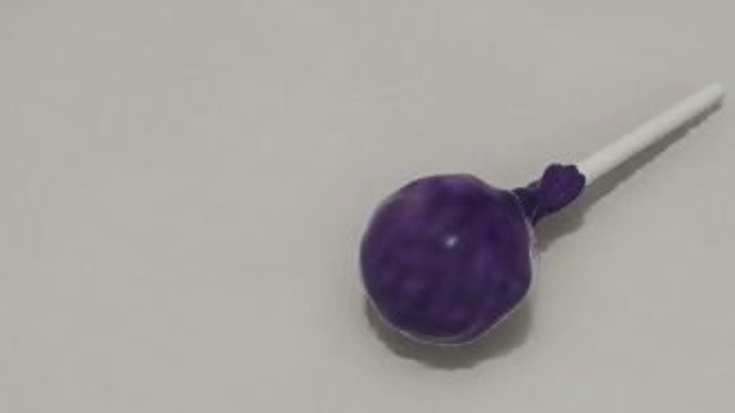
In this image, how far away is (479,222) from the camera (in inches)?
11.26

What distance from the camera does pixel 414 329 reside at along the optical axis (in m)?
0.291

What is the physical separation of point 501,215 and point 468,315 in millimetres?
16

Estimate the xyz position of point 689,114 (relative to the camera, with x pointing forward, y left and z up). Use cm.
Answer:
(33.0, -5.6, 1.6)

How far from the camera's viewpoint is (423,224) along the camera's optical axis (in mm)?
286

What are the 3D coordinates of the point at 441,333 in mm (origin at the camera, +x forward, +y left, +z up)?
(290, -11, -19)

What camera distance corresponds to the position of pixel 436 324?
0.288 metres

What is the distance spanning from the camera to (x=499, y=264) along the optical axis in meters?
0.287

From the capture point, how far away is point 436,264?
28.4 cm

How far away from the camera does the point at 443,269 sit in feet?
0.930

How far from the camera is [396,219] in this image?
288 millimetres

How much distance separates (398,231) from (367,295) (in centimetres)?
1.4
